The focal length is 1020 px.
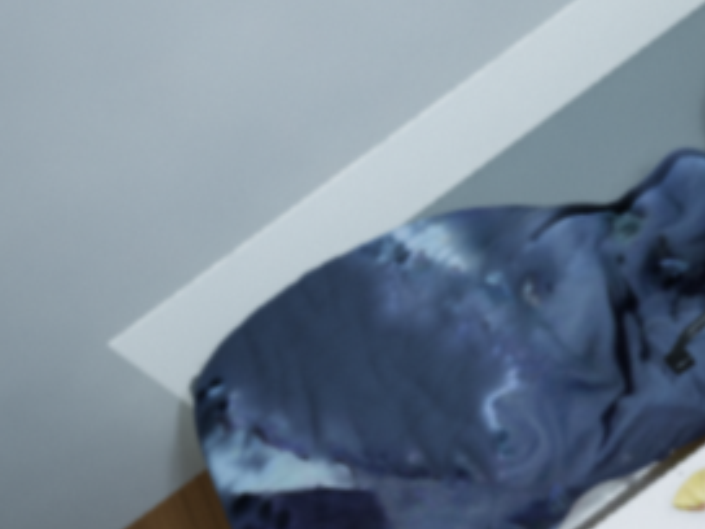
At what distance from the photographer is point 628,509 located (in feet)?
7.220

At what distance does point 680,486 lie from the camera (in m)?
2.175

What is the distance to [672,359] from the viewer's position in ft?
5.729

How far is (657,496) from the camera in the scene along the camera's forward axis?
7.174ft

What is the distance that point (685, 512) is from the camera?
2.142 m

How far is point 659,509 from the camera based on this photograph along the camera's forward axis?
2.170 metres

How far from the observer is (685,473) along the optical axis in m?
2.185

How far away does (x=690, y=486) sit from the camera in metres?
2.112

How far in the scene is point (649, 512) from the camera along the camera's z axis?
2.177 m

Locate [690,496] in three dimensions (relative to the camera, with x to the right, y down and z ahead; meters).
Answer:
(0.710, 0.488, 2.089)
